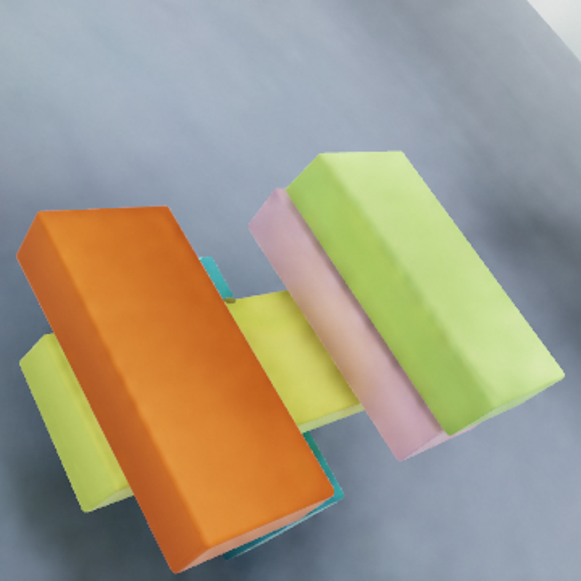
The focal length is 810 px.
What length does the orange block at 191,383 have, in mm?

62 millimeters

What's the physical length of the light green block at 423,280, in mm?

63 millimeters

